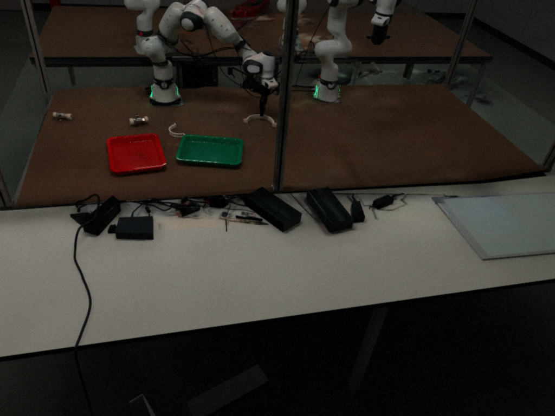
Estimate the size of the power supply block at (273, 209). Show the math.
Actual span ≈ 26.7 cm
Opposite edges: (248, 193), (295, 224)
Span in pixels = √((295 − 248)² + (224 − 193)²) = 56 px
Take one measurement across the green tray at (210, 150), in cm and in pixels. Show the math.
Actual span ≈ 33.4 cm
Opposite edges: (178, 148), (242, 153)
Span in pixels = √((242 − 178)² + (153 − 148)²) = 64 px
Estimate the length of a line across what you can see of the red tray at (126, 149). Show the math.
Actual span ≈ 26.2 cm
Opposite edges: (109, 156), (162, 150)
Span in pixels = √((162 − 109)² + (156 − 150)²) = 53 px
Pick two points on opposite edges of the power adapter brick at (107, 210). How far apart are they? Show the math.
Actual span ≈ 19.0 cm
Opposite edges: (88, 232), (118, 199)
Span in pixels = √((118 − 88)² + (232 − 199)²) = 45 px
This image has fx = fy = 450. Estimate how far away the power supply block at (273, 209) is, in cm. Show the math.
Depth = focal length × actual span ÷ span in pixels = 450 × 26.7 ÷ 56 = 214.6 cm
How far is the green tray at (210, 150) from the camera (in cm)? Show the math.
Depth = focal length × actual span ÷ span in pixels = 450 × 33.4 ÷ 64 = 234.8 cm
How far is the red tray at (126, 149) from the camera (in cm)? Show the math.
Depth = focal length × actual span ÷ span in pixels = 450 × 26.2 ÷ 53 = 222.5 cm
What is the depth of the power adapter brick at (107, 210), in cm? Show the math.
Depth = focal length × actual span ÷ span in pixels = 450 × 19.0 ÷ 45 = 190.0 cm
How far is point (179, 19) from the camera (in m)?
2.41
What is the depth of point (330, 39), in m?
3.99
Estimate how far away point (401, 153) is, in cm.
259.2
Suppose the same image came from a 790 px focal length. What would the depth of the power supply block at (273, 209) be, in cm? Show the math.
Depth = focal length × actual span ÷ span in pixels = 790 × 26.7 ÷ 56 = 376.7 cm
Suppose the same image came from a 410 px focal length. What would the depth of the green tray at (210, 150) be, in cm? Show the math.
Depth = focal length × actual span ÷ span in pixels = 410 × 33.4 ÷ 64 = 214.0 cm
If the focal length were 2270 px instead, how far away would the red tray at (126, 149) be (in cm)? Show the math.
Depth = focal length × actual span ÷ span in pixels = 2270 × 26.2 ÷ 53 = 1122.2 cm
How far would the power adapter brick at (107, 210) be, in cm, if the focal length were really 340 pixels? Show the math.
Depth = focal length × actual span ÷ span in pixels = 340 × 19.0 ÷ 45 = 143.6 cm
